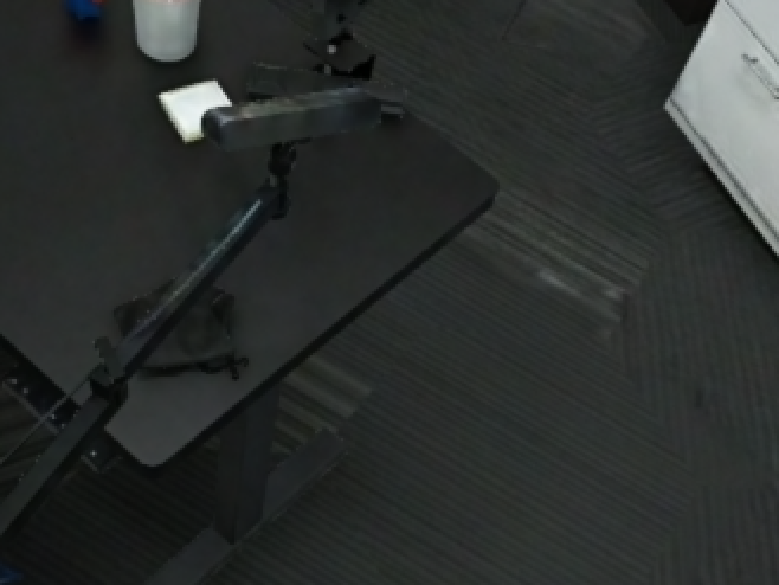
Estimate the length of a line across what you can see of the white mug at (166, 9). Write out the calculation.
Real size ≈ 7.6 cm
Endpoints: (135, 9), (198, 9)
Apparent size = 198 − 135 = 63 px
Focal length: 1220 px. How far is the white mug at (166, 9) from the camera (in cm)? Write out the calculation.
Distance = focal length × real size / apparent size = 1220 × 7.6 / 63 = 147.2 cm
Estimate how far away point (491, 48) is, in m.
2.94
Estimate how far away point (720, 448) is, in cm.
244.4
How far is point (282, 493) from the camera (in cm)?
211.3
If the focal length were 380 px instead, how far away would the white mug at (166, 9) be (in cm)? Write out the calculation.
Distance = focal length × real size / apparent size = 380 × 7.6 / 63 = 45.8 cm
